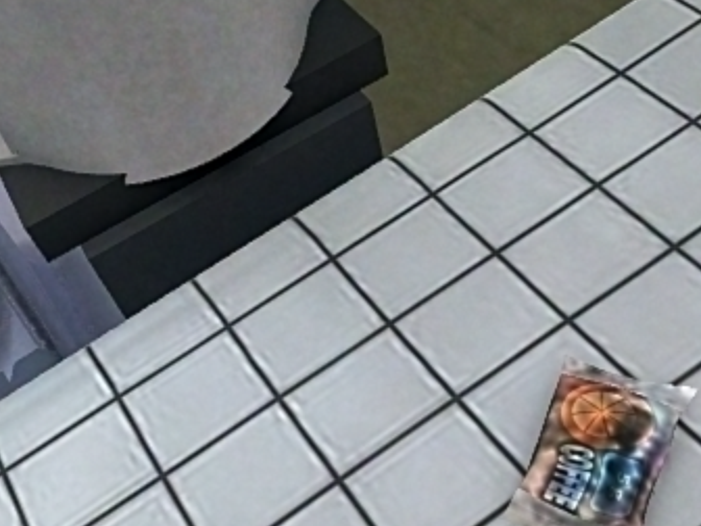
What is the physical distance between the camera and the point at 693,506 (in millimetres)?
281

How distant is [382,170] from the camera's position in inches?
15.05

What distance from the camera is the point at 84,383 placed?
13.53 inches

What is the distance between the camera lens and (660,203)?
348mm

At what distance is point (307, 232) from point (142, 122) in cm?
7.8

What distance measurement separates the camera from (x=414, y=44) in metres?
1.521

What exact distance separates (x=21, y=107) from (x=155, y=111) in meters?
0.055

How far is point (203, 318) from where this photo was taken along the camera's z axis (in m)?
0.352

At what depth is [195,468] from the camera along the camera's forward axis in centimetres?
31.5

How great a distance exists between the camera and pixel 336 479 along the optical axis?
0.304 metres

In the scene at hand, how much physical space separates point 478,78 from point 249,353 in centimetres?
117.6

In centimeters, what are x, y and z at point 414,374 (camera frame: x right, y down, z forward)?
(2.1, 3.8, 32.3)

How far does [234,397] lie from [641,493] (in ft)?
0.446

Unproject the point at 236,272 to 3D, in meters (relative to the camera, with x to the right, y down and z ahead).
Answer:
(-0.045, 0.004, 0.363)
